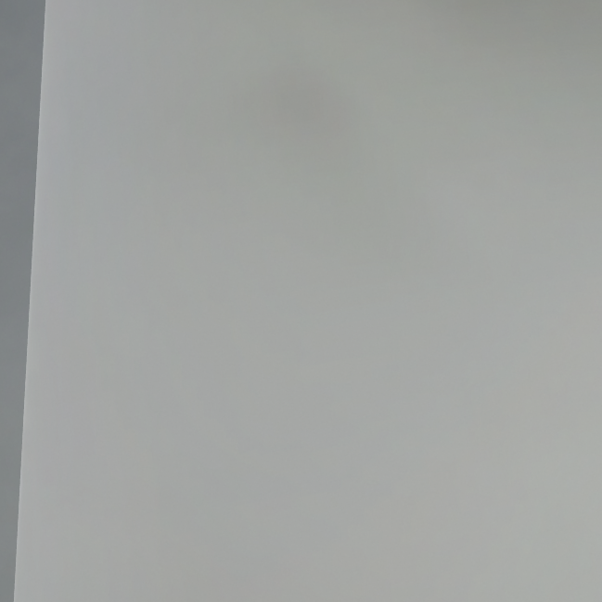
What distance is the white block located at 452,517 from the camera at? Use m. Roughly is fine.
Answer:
0.07
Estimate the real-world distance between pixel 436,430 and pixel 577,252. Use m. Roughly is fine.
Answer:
0.03
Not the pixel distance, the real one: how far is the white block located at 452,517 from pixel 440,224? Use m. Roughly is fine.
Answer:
0.04
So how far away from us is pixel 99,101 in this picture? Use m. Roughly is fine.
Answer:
0.08
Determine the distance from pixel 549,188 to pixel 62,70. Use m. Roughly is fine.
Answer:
0.07
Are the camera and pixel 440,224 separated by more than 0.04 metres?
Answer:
yes
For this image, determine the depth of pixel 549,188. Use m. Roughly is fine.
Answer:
0.07
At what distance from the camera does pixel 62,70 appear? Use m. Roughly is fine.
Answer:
0.08
